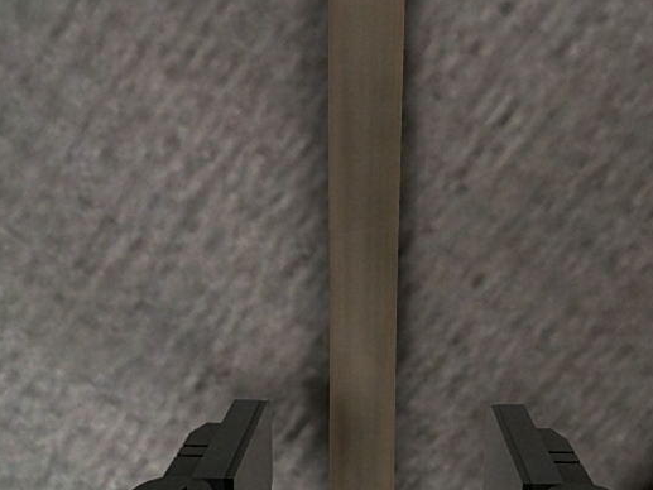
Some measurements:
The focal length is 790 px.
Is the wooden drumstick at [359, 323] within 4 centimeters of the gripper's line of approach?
yes
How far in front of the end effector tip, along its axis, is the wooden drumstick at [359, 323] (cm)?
~1.3 centimeters
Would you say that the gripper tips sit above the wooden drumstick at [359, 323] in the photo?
no
